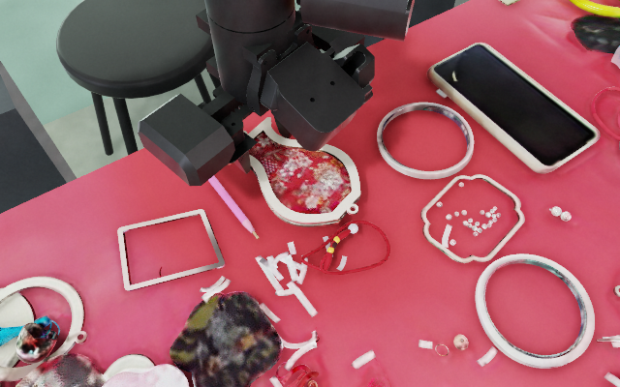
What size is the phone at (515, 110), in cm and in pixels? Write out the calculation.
Physical span ≈ 16.0 cm
Opposite edges: (447, 58), (574, 156)
Span in pixels = √((574 − 447)² + (156 − 58)²) = 160 px
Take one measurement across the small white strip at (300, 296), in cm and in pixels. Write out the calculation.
Physical span ≈ 3.4 cm
Opposite edges: (289, 282), (315, 315)
Span in pixels = √((315 − 289)² + (315 − 282)²) = 42 px
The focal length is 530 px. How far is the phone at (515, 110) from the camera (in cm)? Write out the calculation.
Distance from the camera = focal length × physical span / span in pixels = 530 × 16.0 / 160 = 53.0 cm
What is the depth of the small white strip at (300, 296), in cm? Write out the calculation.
Distance from the camera = focal length × physical span / span in pixels = 530 × 3.4 / 42 = 42.9 cm
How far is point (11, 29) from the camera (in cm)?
168.0
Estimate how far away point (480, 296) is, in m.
0.412
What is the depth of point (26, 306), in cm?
41.2
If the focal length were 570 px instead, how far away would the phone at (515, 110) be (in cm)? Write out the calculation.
Distance from the camera = focal length × physical span / span in pixels = 570 × 16.0 / 160 = 57.0 cm
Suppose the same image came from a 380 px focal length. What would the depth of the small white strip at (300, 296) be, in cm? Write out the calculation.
Distance from the camera = focal length × physical span / span in pixels = 380 × 3.4 / 42 = 30.8 cm
